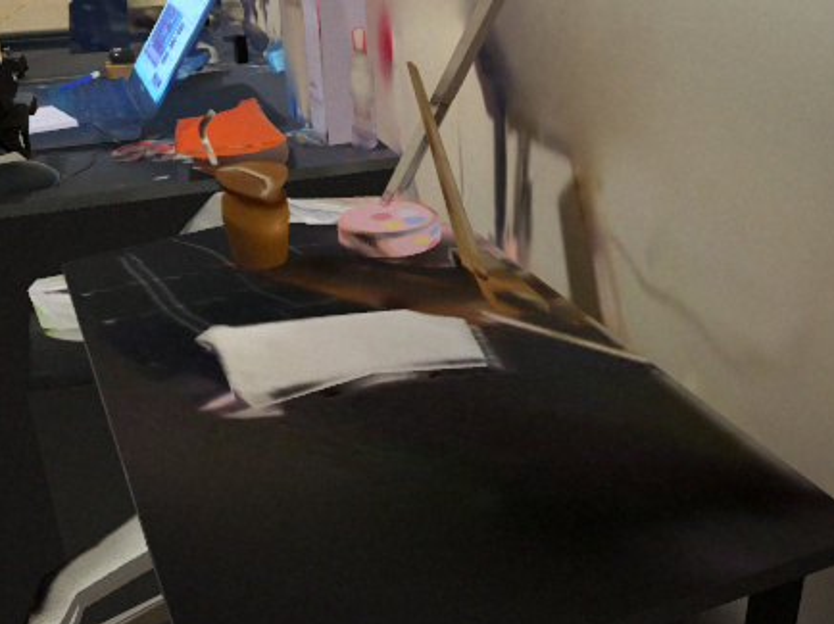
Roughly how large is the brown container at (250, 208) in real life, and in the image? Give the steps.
Physical size ≈ 11.9 cm
Edge pixels: (251, 161), (256, 268)
Apparent size = √((256 − 251)² + (268 − 161)²) = 107 px
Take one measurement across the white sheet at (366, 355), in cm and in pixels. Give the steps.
Physical size ≈ 23.7 cm
Edge pixels: (219, 368), (478, 346)
Apparent size = √((478 − 219)² + (368 − 346)²) = 260 px
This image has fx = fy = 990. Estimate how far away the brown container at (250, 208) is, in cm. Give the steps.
Distance = focal length × physical size / apparent size = 990 × 11.9 / 107 = 110.1 cm
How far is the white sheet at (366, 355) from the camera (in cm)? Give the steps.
Distance = focal length × physical size / apparent size = 990 × 23.7 / 260 = 90.2 cm
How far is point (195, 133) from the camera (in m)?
1.445
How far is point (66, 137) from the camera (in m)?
1.589
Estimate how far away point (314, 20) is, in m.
1.522
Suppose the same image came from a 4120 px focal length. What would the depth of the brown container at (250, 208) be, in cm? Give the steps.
Distance = focal length × physical size / apparent size = 4120 × 11.9 / 107 = 458.2 cm
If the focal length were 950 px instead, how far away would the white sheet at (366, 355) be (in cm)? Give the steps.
Distance = focal length × physical size / apparent size = 950 × 23.7 / 260 = 86.6 cm
